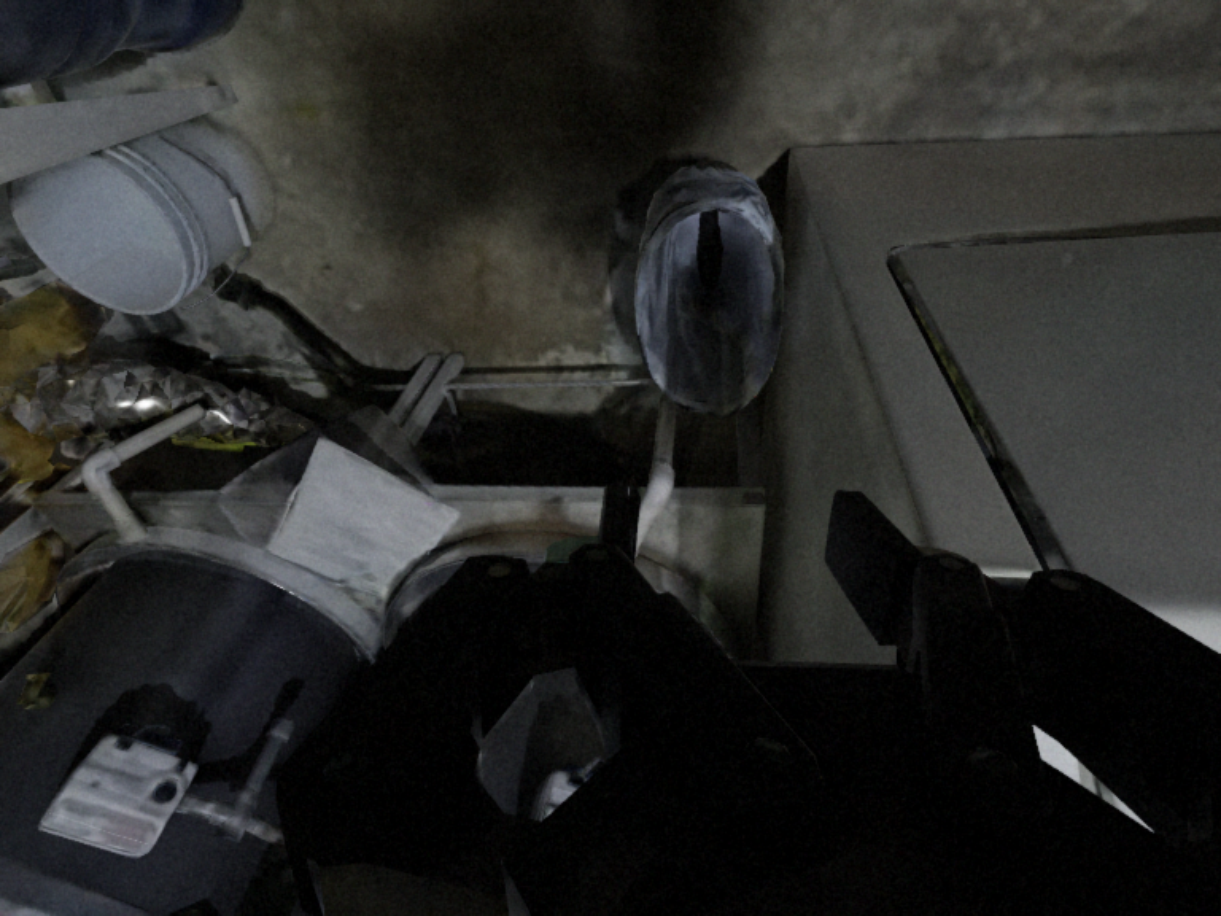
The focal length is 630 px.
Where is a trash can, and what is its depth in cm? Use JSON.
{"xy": [708, 260], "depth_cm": 103.8}
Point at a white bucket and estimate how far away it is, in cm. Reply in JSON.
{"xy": [134, 218], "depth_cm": 104.4}
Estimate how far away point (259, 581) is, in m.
1.025
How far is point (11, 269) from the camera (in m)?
1.001
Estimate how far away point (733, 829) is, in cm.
7.0
